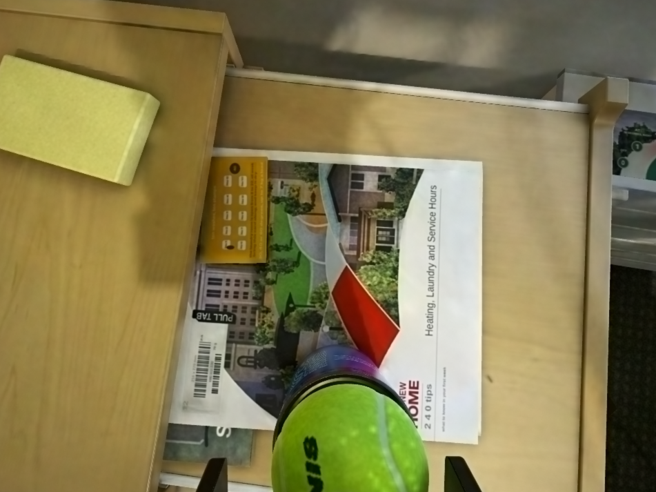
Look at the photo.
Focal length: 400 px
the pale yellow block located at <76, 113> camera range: 28.3 cm.
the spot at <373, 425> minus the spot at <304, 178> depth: -17.9 cm.
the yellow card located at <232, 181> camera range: 32.7 cm.
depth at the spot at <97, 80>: 28.7 cm.
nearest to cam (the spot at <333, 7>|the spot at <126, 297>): The spot at <126, 297>.
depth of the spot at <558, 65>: 44.4 cm.
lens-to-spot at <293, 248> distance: 32.6 cm.
